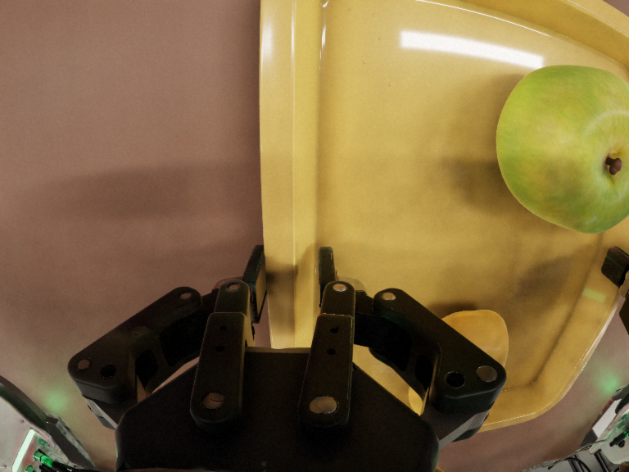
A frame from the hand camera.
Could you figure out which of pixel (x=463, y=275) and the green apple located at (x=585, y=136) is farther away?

Pixel (x=463, y=275).

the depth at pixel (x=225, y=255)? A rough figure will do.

19 cm.

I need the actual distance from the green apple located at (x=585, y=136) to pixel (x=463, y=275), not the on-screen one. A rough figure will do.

12 cm.

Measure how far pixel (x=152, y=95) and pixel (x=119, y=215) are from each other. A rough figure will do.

8 cm.

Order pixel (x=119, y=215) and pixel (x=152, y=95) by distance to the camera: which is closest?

Pixel (x=152, y=95).

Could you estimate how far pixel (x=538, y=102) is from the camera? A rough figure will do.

10 cm.

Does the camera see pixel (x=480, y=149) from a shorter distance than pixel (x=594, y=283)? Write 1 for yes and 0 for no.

1

